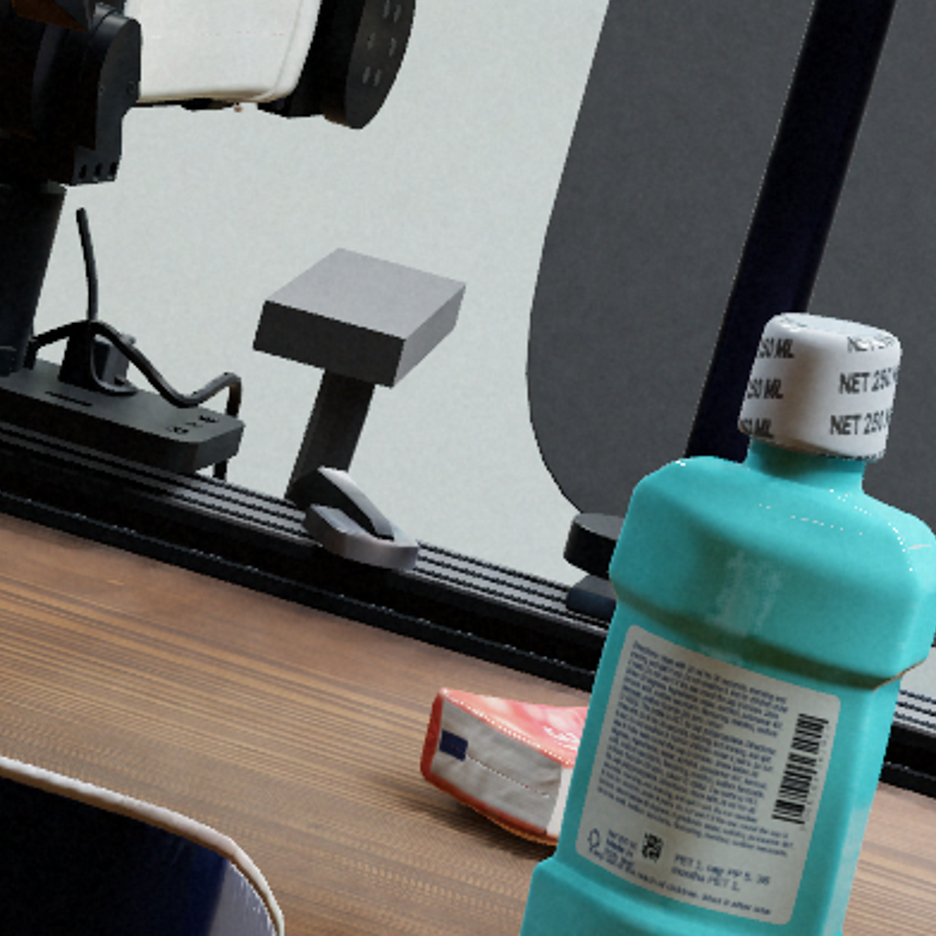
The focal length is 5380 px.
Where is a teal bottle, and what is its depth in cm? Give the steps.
Location: (758, 727)
Edge pixels: (597, 674), (885, 747)
Size in the image = √((885 − 597)² + (747 − 674)²) = 297 px
Physical size ≈ 6.8 cm
Depth = focal length × physical size ÷ size in the image = 5380 × 6.8 ÷ 297 = 123.2 cm
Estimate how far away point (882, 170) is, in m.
2.915
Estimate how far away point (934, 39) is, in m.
2.917
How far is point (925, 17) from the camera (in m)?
2.917
